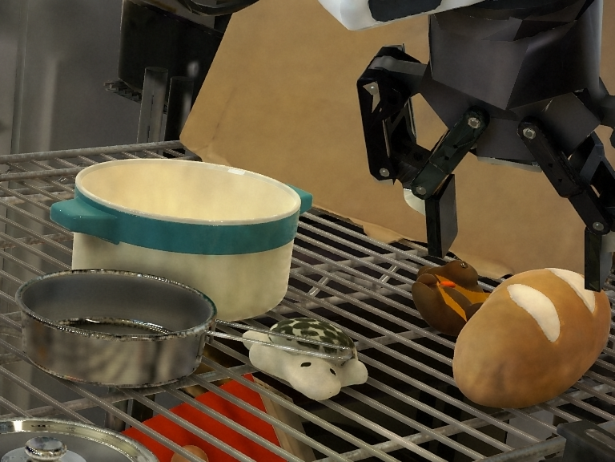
1. Tell me the distance from the viewpoint to the silver metal pot near (74, 321).
0.872 m
2. How far does the brown bread loaf near (493, 351) lie from the point of view of this shot?
0.816 m
3. What's the z-distance of point (501, 97) from the camera?
0.702 m
4. Give an estimate of the distance between the brown bread loaf near (493, 351) and the silver metal pot near (74, 321).
0.218 m
5. Distance from camera to point (423, 455): does it exceed 1.6 m? Return a boolean.
false
